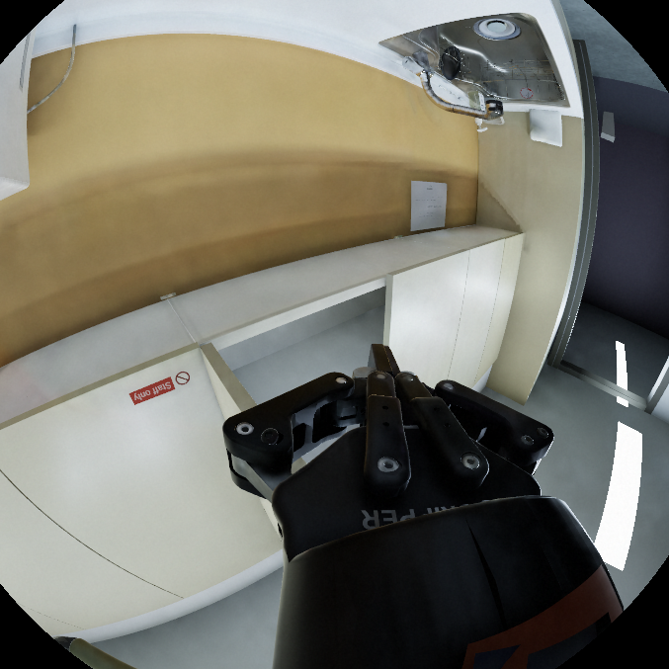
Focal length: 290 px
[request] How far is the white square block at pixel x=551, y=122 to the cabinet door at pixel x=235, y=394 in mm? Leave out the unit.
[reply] 1667
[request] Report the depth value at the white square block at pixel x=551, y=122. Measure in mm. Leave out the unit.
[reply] 815
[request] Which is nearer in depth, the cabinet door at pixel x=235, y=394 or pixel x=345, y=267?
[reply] cabinet door at pixel x=235, y=394
